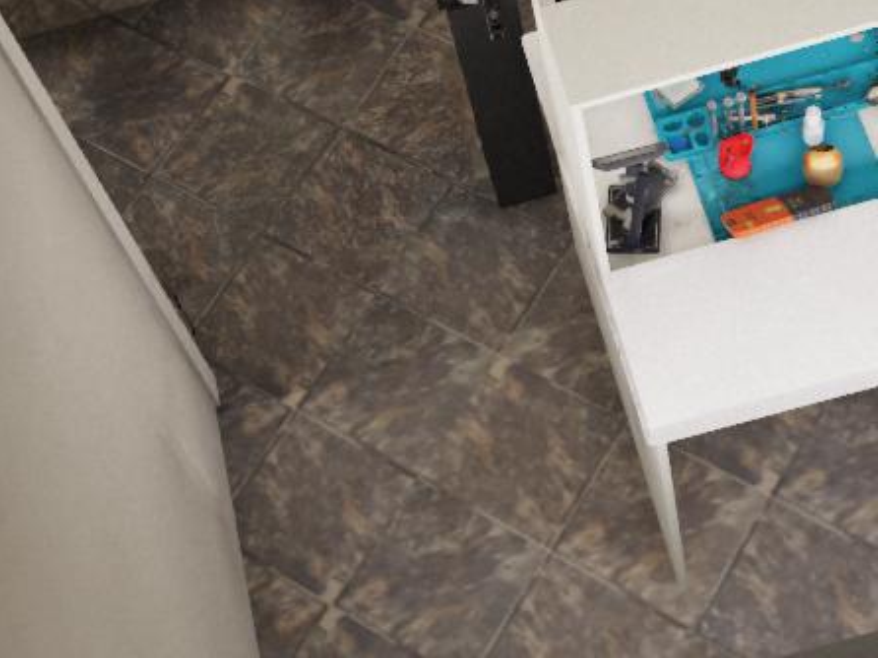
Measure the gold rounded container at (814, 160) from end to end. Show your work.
Physical span ≈ 7.9 cm
Opposite edges: (822, 144), (822, 187)
Span in the image = 187 - 144 = 43 px
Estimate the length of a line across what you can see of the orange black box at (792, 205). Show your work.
Physical span ≈ 19.2 cm
Opposite edges: (726, 227), (830, 194)
Span in the image = √((830 - 726)² + (227 - 194)²) = 109 px
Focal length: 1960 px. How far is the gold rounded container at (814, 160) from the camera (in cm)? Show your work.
Distance from the camera = focal length × physical span / span in the image = 1960 × 7.9 / 43 = 360.1 cm
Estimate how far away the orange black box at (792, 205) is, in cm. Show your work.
Distance from the camera = focal length × physical span / span in the image = 1960 × 19.2 / 109 = 345.2 cm
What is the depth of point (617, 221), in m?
3.573
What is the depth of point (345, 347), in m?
4.461
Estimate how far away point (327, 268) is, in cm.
457.6
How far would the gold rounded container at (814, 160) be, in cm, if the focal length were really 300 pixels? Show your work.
Distance from the camera = focal length × physical span / span in the image = 300 × 7.9 / 43 = 55.1 cm
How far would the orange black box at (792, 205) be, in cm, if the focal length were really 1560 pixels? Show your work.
Distance from the camera = focal length × physical span / span in the image = 1560 × 19.2 / 109 = 274.8 cm
